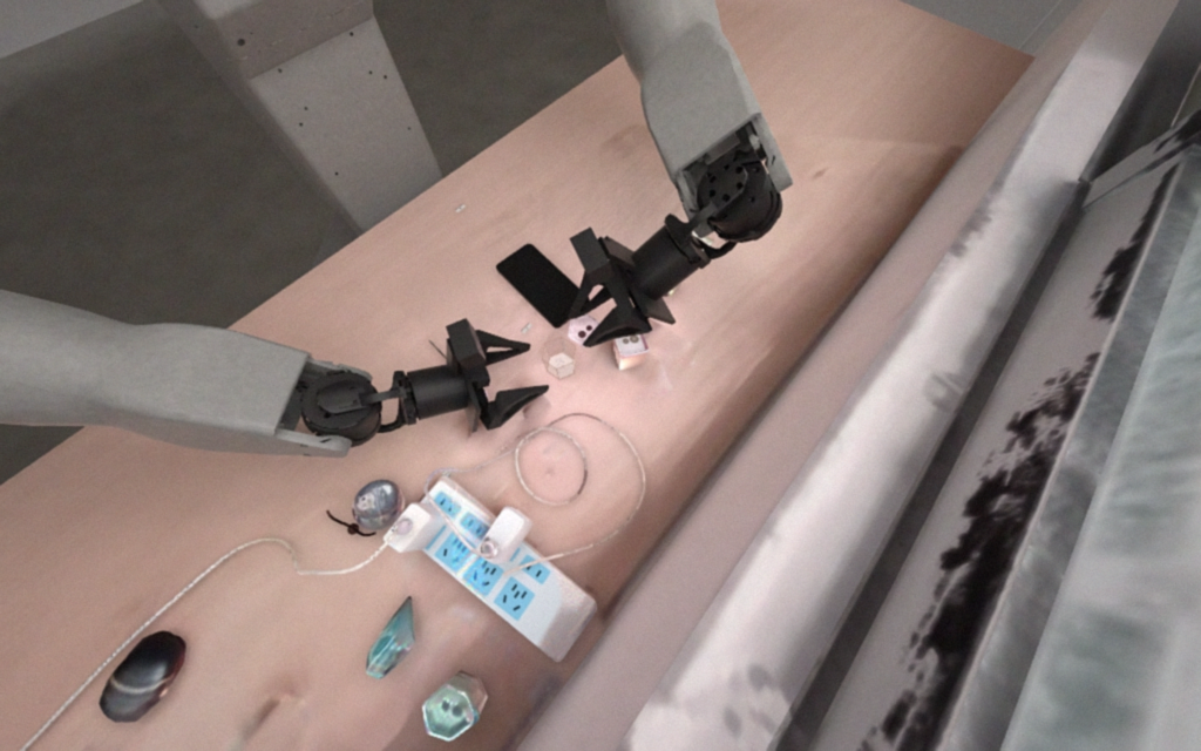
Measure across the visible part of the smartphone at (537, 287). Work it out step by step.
Physical span ≈ 7.4 cm
Opposite edges: (525, 300), (558, 267)
Apparent span = √((558 − 525)² + (300 − 267)²) = 47 px
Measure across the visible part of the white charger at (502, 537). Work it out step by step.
Physical span ≈ 5.8 cm
Opposite edges: (488, 560), (521, 511)
Apparent span = √((521 − 488)² + (560 − 511)²) = 59 px
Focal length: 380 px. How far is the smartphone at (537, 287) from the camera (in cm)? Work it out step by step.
Depth = focal length × physical span ÷ apparent span = 380 × 7.4 ÷ 47 = 59.8 cm
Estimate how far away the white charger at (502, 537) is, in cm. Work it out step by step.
Depth = focal length × physical span ÷ apparent span = 380 × 5.8 ÷ 59 = 37.4 cm
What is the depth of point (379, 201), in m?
0.661
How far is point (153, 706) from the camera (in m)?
0.387
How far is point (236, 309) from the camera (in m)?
1.424
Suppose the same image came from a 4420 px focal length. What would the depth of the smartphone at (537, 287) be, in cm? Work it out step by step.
Depth = focal length × physical span ÷ apparent span = 4420 × 7.4 ÷ 47 = 695.9 cm
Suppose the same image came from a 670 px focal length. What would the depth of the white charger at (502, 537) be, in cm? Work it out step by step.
Depth = focal length × physical span ÷ apparent span = 670 × 5.8 ÷ 59 = 65.9 cm
